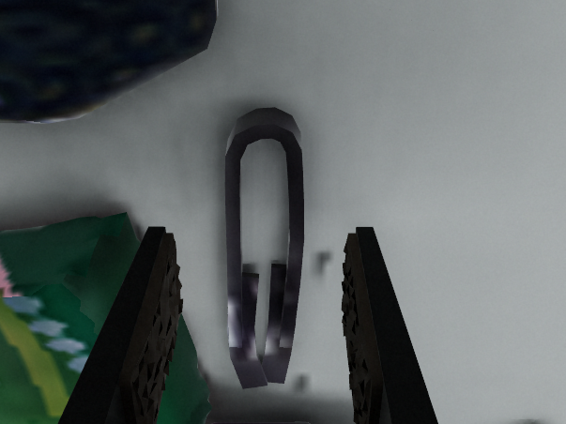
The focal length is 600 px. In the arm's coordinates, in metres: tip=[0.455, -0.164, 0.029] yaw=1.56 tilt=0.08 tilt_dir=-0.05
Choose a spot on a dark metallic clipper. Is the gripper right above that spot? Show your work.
Dark metallic clipper: pixel (247, 353)
Going straight down, the gripper lands at: (265, 203)
Error right in the picture ≈ -0.007 m
Error up in the picture ≈ -0.059 m
Picture right, in the arm's axes = (cos(yaw), sin(yaw)) = (cos(1.56), sin(1.56)) = (0.011, 1.000)
Picture up, in the arm's axes = (-sin(yaw), cos(yaw)) = (-1.000, 0.011)
Move = error right × picture right + error up × picture up = -0.007 × (0.011, 1.000) + (-0.059) × (-1.000, 0.011) = (0.059, -0.008) m
Target = tip + move = (0.455, -0.164) + (0.059, -0.008) = (0.514, -0.172) m
Length of the move = √(0.059² + (-0.008)²) = 0.060 m
Lined up (within 0.02 m)? 0.060 ≥ 0.02, so no
